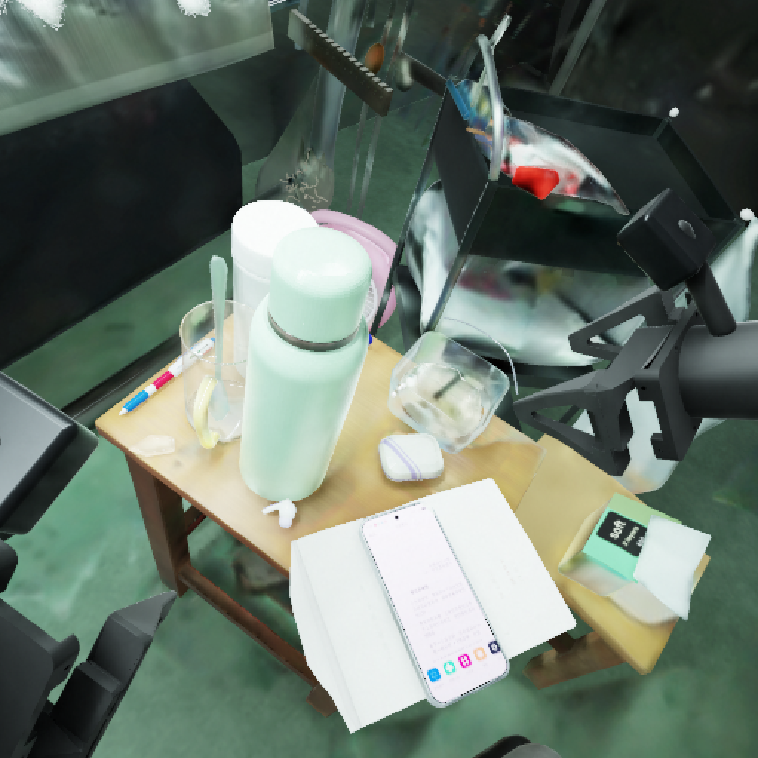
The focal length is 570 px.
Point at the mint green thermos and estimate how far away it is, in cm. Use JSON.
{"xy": [310, 380], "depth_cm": 36.8}
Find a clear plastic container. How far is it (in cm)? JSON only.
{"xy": [447, 401], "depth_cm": 58.1}
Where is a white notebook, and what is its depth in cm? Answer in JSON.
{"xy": [368, 687], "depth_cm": 43.6}
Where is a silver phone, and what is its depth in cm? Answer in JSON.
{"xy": [410, 565], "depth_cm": 48.5}
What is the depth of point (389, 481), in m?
0.549
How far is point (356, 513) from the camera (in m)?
0.523
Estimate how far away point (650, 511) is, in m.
0.737
